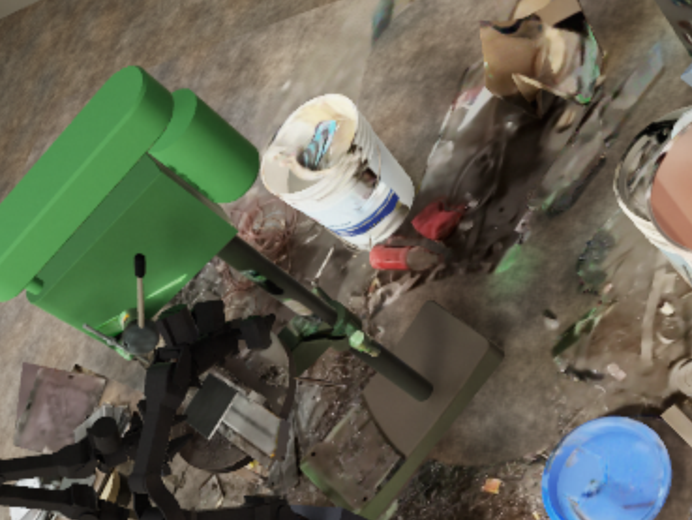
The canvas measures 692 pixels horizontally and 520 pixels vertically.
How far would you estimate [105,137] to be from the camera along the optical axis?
5.574 ft

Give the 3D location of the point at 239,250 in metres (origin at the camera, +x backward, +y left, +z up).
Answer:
(-2.017, 0.223, 0.020)

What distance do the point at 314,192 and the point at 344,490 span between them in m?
0.85

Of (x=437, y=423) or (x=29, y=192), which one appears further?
(x=437, y=423)

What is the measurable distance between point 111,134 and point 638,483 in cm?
136.3

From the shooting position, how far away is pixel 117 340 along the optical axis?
1.99 m

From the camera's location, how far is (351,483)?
2.57 meters

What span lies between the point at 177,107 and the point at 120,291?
1.275ft

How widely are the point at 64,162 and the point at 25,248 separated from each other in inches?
6.78

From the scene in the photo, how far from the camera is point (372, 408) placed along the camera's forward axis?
2667mm

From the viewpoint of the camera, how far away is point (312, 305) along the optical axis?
219.4cm

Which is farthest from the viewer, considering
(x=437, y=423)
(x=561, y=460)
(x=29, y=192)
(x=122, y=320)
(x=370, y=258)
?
(x=370, y=258)

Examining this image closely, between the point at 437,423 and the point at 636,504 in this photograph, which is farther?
the point at 437,423

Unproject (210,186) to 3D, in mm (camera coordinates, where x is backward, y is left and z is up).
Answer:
(-1867, 260, 141)

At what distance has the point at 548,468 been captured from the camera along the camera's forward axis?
7.440 feet

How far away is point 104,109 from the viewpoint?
5.739 feet

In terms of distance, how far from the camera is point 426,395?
255.0 centimetres
